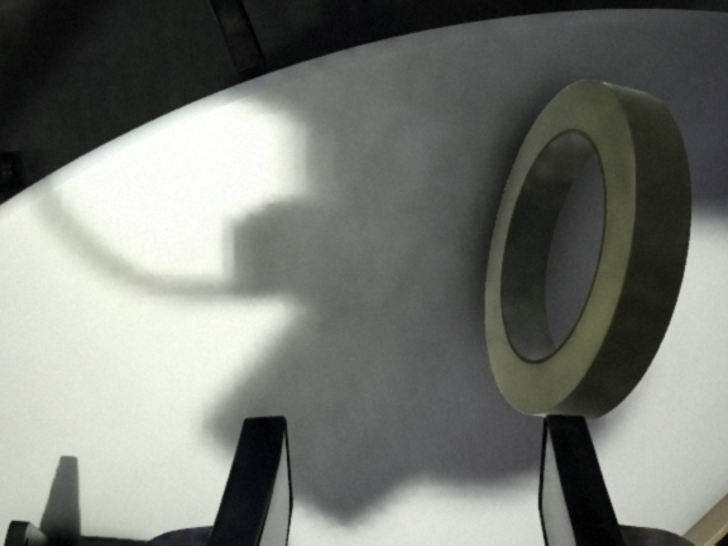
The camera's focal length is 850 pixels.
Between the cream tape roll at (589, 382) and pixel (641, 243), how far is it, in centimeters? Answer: 4.4 cm
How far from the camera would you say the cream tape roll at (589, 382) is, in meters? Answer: 0.246 m
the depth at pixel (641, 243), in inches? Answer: 9.1 in
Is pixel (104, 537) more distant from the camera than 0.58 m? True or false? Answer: false
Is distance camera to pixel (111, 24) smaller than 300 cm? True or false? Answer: true
